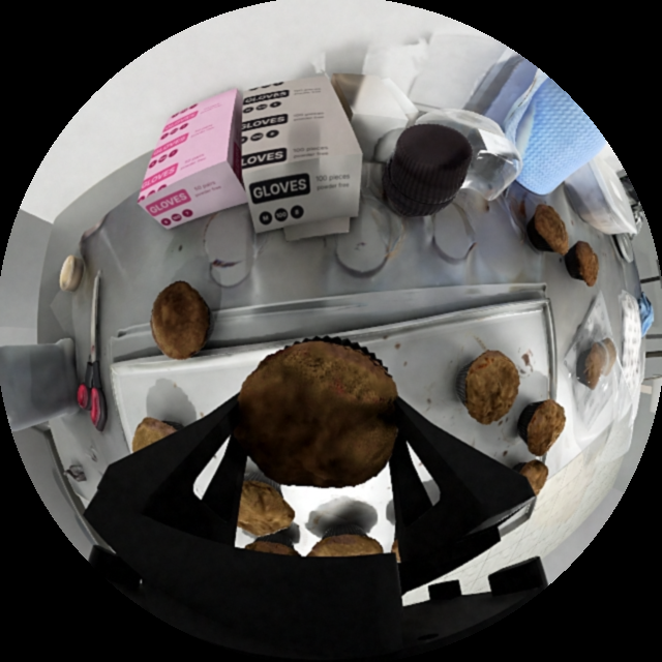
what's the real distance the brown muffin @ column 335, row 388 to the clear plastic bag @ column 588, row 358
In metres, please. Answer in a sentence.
The vector from the brown muffin @ column 335, row 388 to the clear plastic bag @ column 588, row 358 has a length of 0.421 metres.

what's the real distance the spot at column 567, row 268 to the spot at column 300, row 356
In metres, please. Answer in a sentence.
The vector from the spot at column 567, row 268 to the spot at column 300, row 356 has a length of 0.466 metres.

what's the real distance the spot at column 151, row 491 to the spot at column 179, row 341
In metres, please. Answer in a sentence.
The vector from the spot at column 151, row 491 to the spot at column 179, row 341 has a length of 0.168 metres.

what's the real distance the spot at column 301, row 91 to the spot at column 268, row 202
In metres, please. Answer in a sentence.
The vector from the spot at column 301, row 91 to the spot at column 268, row 202 has a length of 0.167 metres.

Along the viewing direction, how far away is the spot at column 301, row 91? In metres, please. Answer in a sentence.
The spot at column 301, row 91 sits 0.170 metres from the camera.

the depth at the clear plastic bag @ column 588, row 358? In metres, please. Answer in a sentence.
The range from the camera to the clear plastic bag @ column 588, row 358 is 0.198 metres.

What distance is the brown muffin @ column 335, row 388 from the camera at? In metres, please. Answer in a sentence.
The brown muffin @ column 335, row 388 sits 0.082 metres from the camera.

